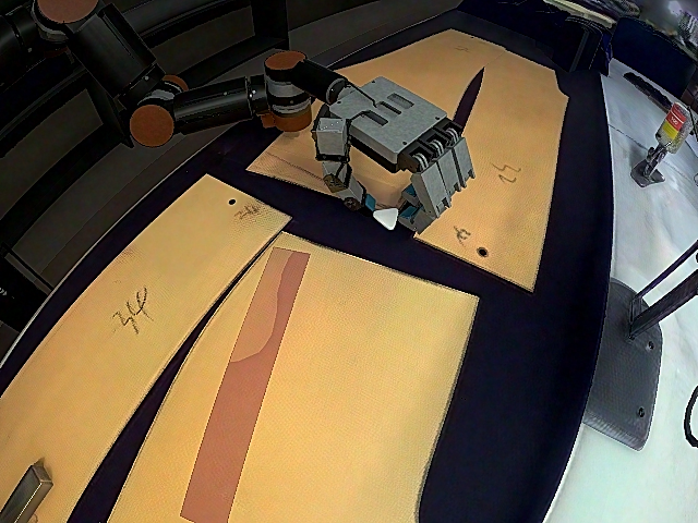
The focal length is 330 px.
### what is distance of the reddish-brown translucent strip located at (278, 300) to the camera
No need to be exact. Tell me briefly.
Roughly 41 centimeters.

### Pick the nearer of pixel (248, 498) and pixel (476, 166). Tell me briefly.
Pixel (248, 498), by the look of it.

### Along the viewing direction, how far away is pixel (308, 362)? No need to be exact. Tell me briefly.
The camera is 37 centimeters from pixel (308, 362).

